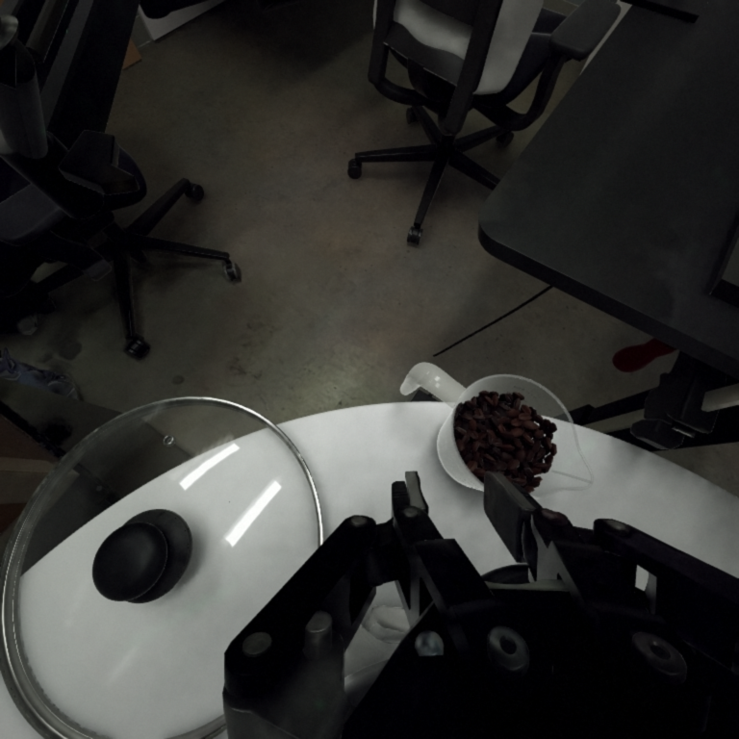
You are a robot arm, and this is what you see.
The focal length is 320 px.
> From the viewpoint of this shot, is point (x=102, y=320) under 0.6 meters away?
No.
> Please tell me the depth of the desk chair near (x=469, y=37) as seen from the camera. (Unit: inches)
Approximately 29.9 inches.
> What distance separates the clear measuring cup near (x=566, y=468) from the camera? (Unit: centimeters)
Approximately 21.1 centimeters.
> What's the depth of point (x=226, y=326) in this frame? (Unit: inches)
Approximately 43.4 inches.
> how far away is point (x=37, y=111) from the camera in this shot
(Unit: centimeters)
Approximately 11.3 centimeters.
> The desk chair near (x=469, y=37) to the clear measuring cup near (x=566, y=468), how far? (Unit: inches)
Approximately 40.1 inches.
